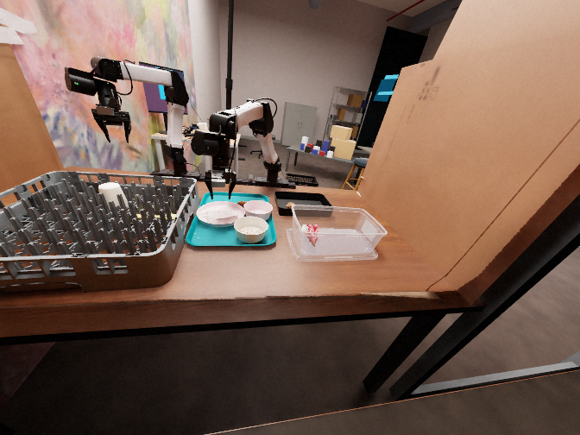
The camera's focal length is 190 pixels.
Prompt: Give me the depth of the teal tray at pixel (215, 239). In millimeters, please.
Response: 669 mm

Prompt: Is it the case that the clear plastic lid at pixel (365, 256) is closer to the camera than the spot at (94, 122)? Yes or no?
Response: yes

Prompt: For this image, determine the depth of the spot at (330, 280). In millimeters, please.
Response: 594 mm

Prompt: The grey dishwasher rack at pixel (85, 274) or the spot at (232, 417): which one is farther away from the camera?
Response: the spot at (232, 417)

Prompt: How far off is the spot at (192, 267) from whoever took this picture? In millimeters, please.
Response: 556 mm

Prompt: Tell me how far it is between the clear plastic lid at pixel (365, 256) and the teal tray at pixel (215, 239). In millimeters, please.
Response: 534 mm

